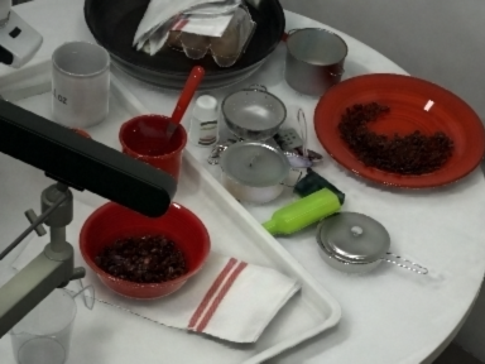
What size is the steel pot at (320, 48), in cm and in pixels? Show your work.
Real size ≈ 8.8 cm
Opposite edges: (285, 59), (343, 64)
Size in pixels = √((343 − 285)² + (64 − 59)²) = 58 px
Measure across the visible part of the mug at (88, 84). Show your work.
Real size ≈ 8.0 cm
Opposite edges: (52, 84), (109, 84)
Size in pixels = 109 − 52 = 57 px
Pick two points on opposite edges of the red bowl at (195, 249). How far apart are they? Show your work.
Real size ≈ 16.2 cm
Opposite edges: (79, 250), (209, 250)
Size in pixels = 209 − 79 = 130 px
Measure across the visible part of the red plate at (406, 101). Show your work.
Real size ≈ 25.9 cm
Opposite edges: (314, 109), (484, 152)
Size in pixels = √((484 − 314)² + (152 − 109)²) = 175 px
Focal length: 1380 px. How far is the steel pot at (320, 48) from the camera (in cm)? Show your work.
Distance from the camera = focal length × real size ÷ size in pixels = 1380 × 8.8 ÷ 58 = 209.4 cm
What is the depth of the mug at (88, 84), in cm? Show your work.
Distance from the camera = focal length × real size ÷ size in pixels = 1380 × 8.0 ÷ 57 = 193.7 cm
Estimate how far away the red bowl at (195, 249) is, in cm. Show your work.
Distance from the camera = focal length × real size ÷ size in pixels = 1380 × 16.2 ÷ 130 = 172.0 cm
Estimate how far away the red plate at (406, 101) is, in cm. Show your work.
Distance from the camera = focal length × real size ÷ size in pixels = 1380 × 25.9 ÷ 175 = 204.2 cm
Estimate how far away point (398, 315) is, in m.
1.79
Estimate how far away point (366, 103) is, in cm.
210.4
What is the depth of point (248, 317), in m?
1.72
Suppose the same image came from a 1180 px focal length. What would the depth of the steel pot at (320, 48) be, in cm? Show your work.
Distance from the camera = focal length × real size ÷ size in pixels = 1180 × 8.8 ÷ 58 = 179.0 cm
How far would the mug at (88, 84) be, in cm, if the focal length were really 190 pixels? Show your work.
Distance from the camera = focal length × real size ÷ size in pixels = 190 × 8.0 ÷ 57 = 26.7 cm
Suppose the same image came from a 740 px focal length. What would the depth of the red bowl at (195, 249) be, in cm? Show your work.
Distance from the camera = focal length × real size ÷ size in pixels = 740 × 16.2 ÷ 130 = 92.2 cm
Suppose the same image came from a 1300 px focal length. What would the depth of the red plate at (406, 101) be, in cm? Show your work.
Distance from the camera = focal length × real size ÷ size in pixels = 1300 × 25.9 ÷ 175 = 192.4 cm
